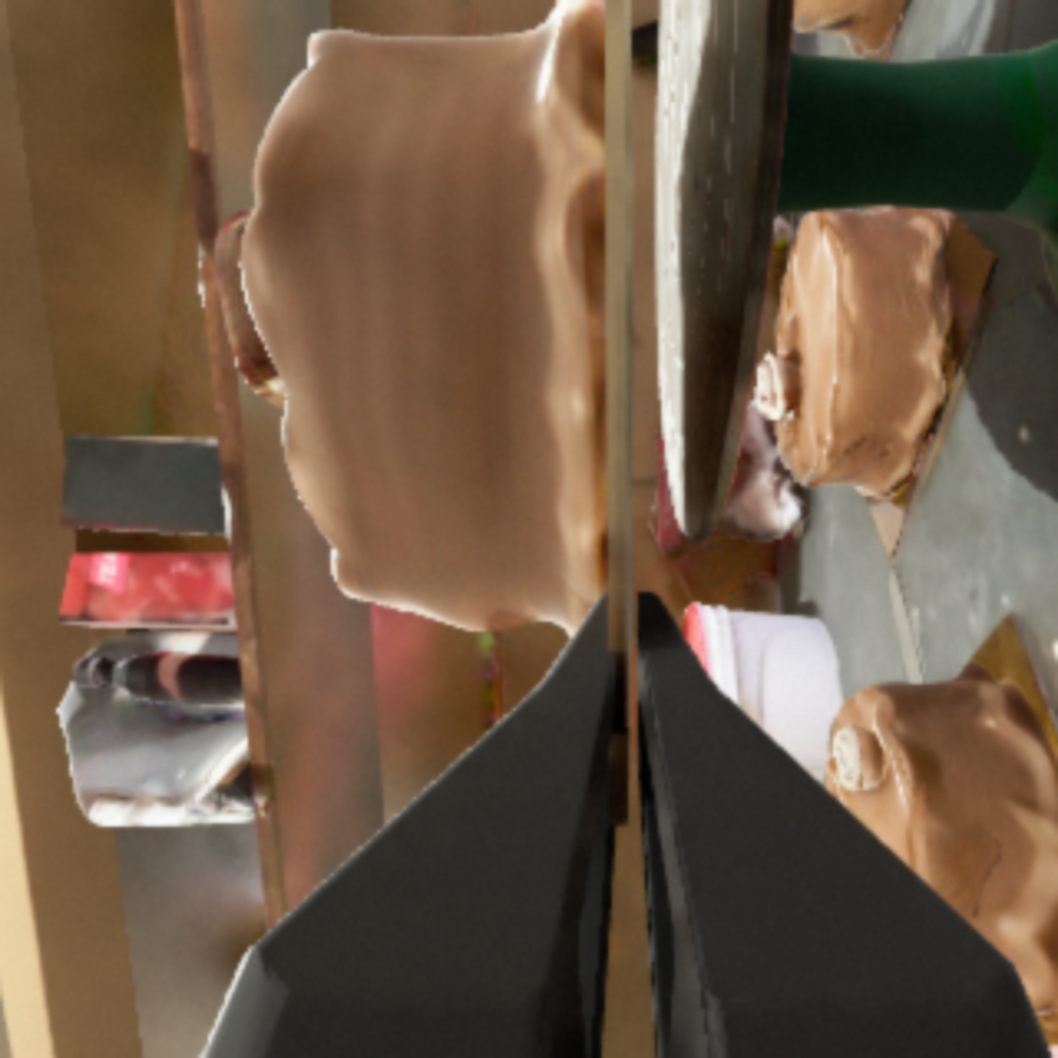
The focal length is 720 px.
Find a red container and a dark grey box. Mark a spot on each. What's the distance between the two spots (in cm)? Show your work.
Red container: at (97, 603), depth ≈ 60.9 cm
Dark grey box: at (160, 477), depth ≈ 60.9 cm
Gap in the image plane ≈ 11.9 cm
Depth gap = 60.9 - 60.9 = 0.0 cm
Total distance = sqrt(gap in the image plane^2 + depth gap^2) = sqrt(11.9^2 + 0.0^2) = 11.9 cm
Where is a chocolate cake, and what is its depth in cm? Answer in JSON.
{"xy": [490, 358], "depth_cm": 11.2}
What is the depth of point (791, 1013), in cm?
4.0
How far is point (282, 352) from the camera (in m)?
0.12
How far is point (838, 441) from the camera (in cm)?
44.3
